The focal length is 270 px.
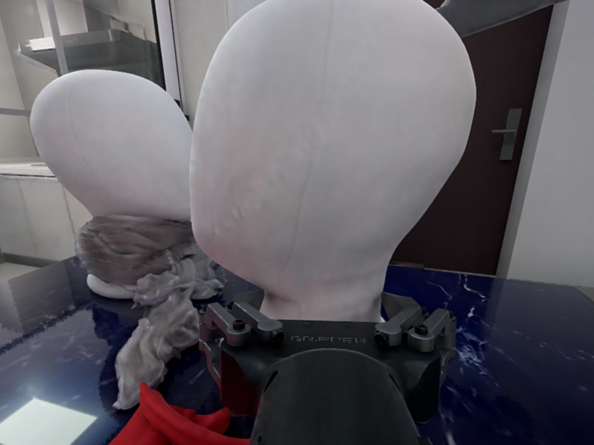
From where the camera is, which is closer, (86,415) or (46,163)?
(86,415)

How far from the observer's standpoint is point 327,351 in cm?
8.7

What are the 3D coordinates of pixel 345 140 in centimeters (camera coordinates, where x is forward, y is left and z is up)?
(13.3, -2.4, 4.0)

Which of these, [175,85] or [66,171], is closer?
[66,171]

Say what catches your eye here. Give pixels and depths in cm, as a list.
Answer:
- grey scarf (104, 249): 34.2 cm

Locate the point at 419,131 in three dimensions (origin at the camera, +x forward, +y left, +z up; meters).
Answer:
(0.135, -0.062, 0.046)

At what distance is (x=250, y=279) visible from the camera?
20.3cm

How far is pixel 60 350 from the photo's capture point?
27.6 centimetres

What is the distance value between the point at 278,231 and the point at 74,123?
297 mm

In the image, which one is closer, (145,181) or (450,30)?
(450,30)

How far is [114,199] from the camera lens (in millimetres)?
337

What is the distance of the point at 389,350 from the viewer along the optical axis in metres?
0.111

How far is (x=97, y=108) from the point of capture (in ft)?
1.014

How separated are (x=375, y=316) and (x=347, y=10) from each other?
20.3cm

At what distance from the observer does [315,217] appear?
151mm

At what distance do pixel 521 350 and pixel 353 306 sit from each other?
0.680ft

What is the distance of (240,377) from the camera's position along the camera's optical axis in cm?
10.5

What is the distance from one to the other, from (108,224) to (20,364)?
155 millimetres
